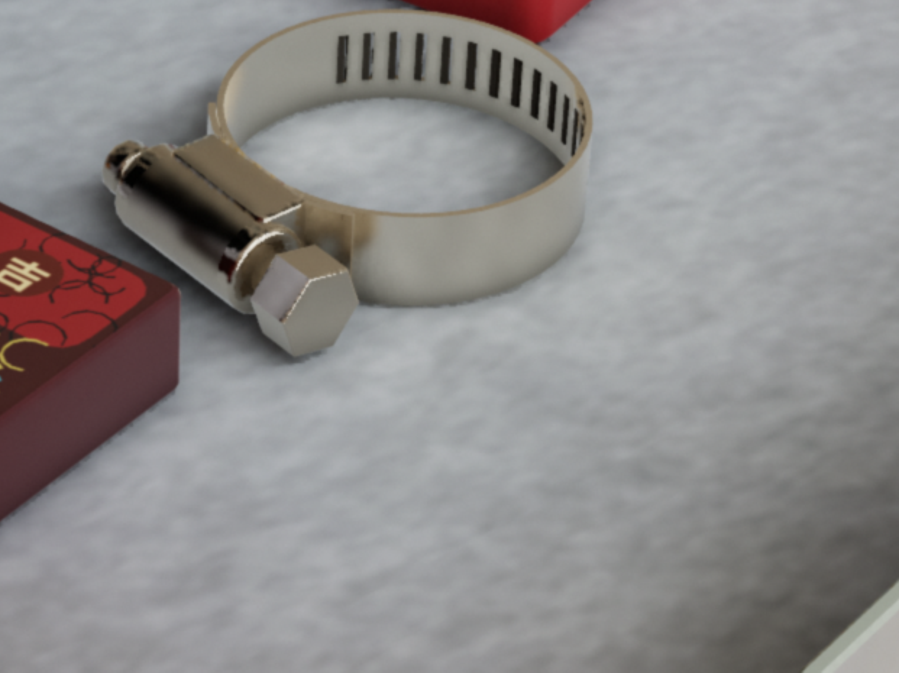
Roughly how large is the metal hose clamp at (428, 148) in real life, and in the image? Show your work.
Real span ≈ 4.4 cm
Edge pixels: (143, 240), (587, 97)
Span in the image = √((587 - 143)² + (240 - 97)²) = 466 px
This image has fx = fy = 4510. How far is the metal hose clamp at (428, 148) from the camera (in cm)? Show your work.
Depth = focal length × real span / span in the image = 4510 × 4.4 / 466 = 42.6 cm
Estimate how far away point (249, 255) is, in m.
0.390
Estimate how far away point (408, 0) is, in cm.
43.9
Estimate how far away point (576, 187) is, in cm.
40.5
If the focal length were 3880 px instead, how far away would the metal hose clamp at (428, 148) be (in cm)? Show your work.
Depth = focal length × real span / span in the image = 3880 × 4.4 / 466 = 36.6 cm
